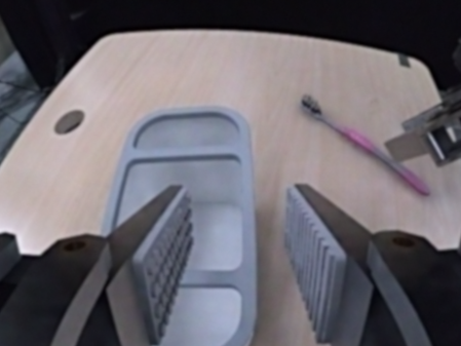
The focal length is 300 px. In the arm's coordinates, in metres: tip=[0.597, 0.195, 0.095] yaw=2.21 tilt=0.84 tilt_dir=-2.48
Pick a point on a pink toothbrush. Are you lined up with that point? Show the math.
Pink toothbrush: at (311, 110)
Spot straight below the gripper: (245, 308)
Offset right in the picture: about 0.082 m
Offset up in the picture: about 0.217 m
Picture right, in the arm's axes = (cos(yaw), sin(yaw)) = (cos(2.21), sin(2.21)) = (-0.597, 0.803)
Picture up, in the arm's axes = (-sin(yaw), cos(yaw)) = (-0.803, -0.597)
Move = offset right * picture right + offset up * picture up = 0.082 * (-0.597, 0.803) + 0.217 * (-0.803, -0.597) = (-0.223, -0.064) m
Target = tip + move = (0.597, 0.195) + (-0.223, -0.064) = (0.374, 0.131) m
Distance to move = sqrt((-0.223)^2 + (-0.064)^2) = 0.232 m
Lined up (within 0.02 m)? 0.232 >= 0.02, so no
